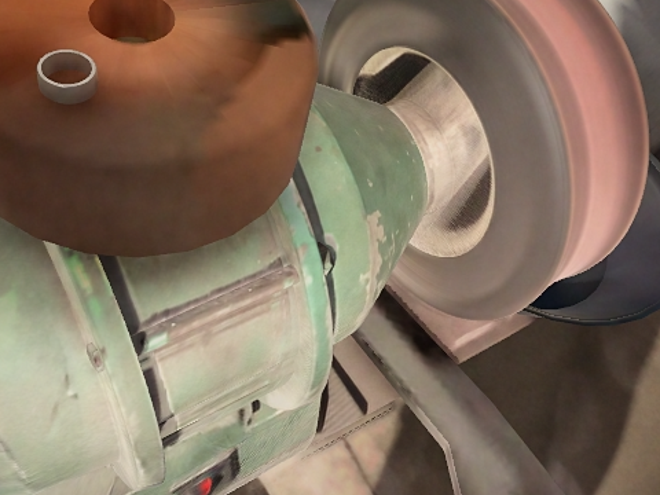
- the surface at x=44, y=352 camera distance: 7.4 inches
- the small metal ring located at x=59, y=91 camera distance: 5.8 inches
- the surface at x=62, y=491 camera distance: 10.7 inches
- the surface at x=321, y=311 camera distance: 8.6 inches
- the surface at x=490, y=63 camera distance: 10.3 inches
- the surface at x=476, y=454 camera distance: 14.9 inches
